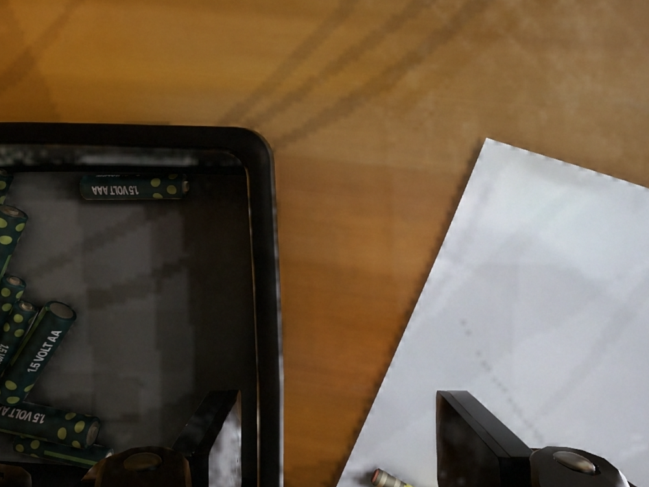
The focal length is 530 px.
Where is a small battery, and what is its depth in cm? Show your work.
Position in the image: (157, 190)
Endpoints: (79, 187), (189, 186)
Span in pixels = √((189 − 79)² + (187 − 186)²) = 110 px
True span ≈ 4.5 cm
Depth = focal length × true span ÷ span in pixels = 530 × 4.5 ÷ 110 = 21.7 cm
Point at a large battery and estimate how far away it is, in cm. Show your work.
Position in the image: (17, 374)
Endpoints: (1, 403), (65, 304)
Span in pixels = √((65 − 1)² + (403 − 304)²) = 118 px
True span ≈ 5.1 cm
Depth = focal length × true span ÷ span in pixels = 530 × 5.1 ÷ 118 = 22.9 cm
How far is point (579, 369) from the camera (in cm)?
21.5
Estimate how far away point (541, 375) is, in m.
0.219
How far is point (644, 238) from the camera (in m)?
0.195
